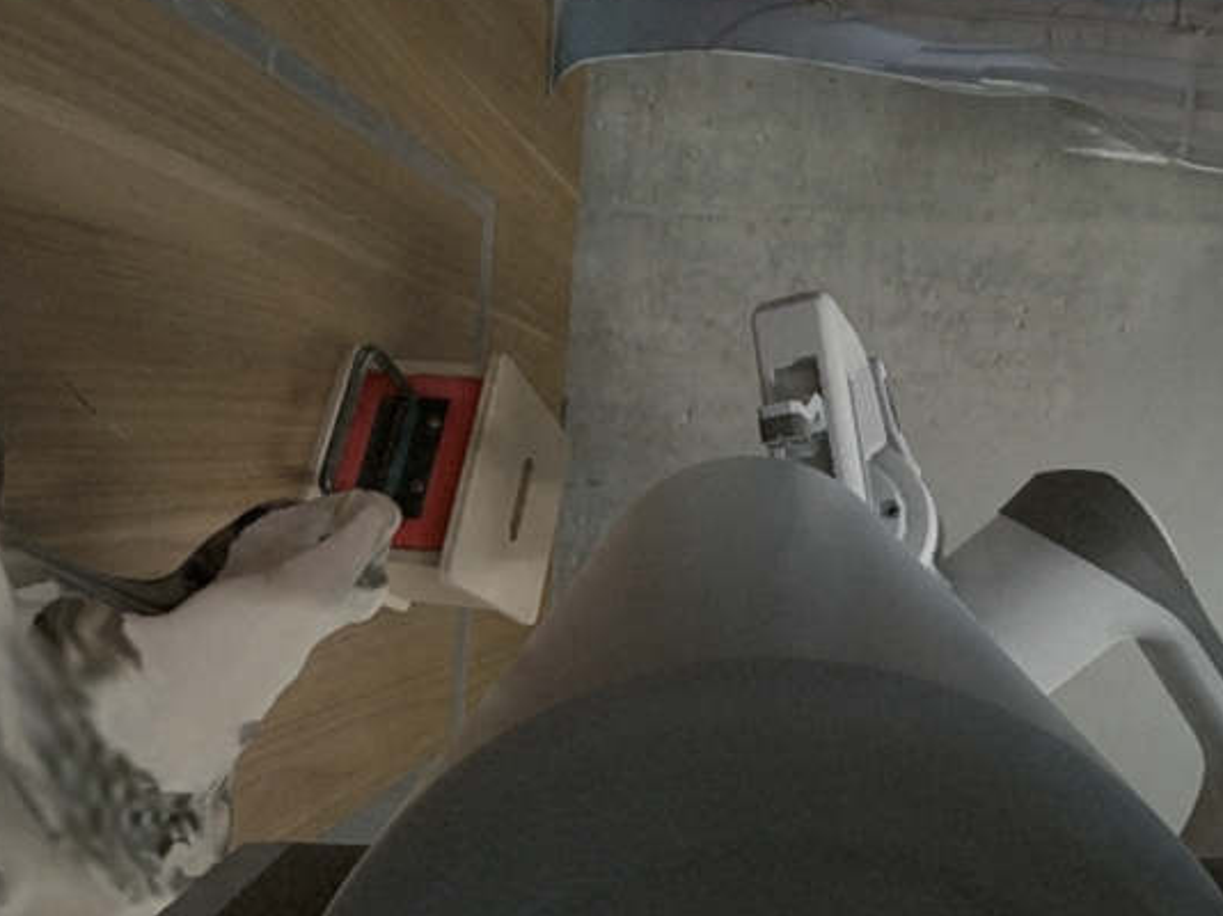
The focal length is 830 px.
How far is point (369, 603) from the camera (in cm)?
31.1
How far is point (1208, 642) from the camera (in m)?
0.441
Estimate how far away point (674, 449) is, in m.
0.950
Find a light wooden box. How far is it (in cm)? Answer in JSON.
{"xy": [475, 553], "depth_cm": 50.5}
